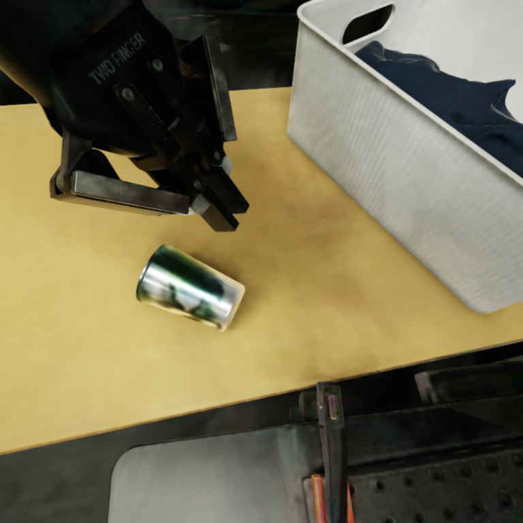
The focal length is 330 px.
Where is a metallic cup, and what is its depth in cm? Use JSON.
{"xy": [187, 293], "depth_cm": 30.6}
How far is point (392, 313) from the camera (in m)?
0.37
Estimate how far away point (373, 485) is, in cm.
27.1
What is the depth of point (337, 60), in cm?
33.8
